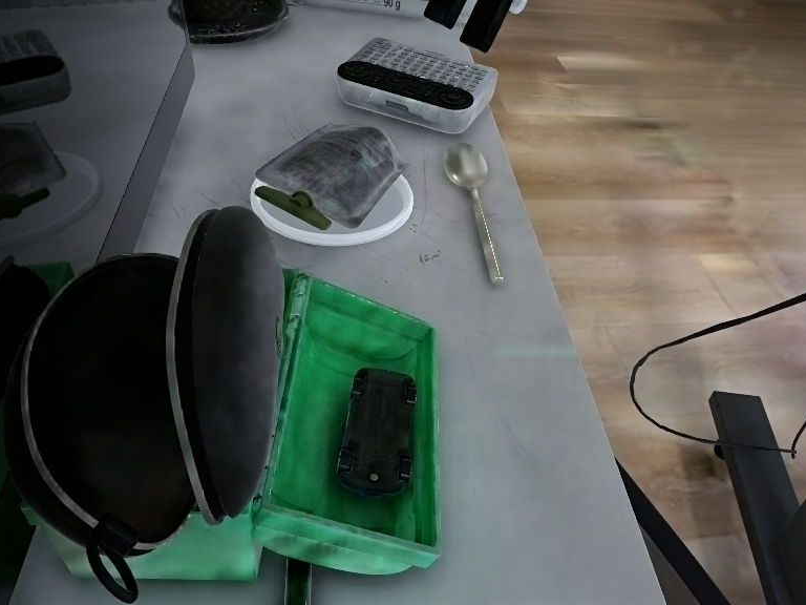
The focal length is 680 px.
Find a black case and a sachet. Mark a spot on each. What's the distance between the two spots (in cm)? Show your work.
Black case: pixel (155, 400), depth ~ 29.0 cm
Sachet: pixel (338, 168), depth ~ 47.7 cm
Offset across the image ~ 14.4 cm
Depth offset = 47.7 - 29.0 = 18.7 cm
Straight-line distance = sqrt(offset across the image**2 + depth offset**2) = sqrt(14.4**2 + 18.7**2) = 23.6 cm
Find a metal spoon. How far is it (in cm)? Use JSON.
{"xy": [457, 158], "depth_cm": 55.7}
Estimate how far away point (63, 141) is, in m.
0.295
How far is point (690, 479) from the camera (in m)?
1.106
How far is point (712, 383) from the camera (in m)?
1.276
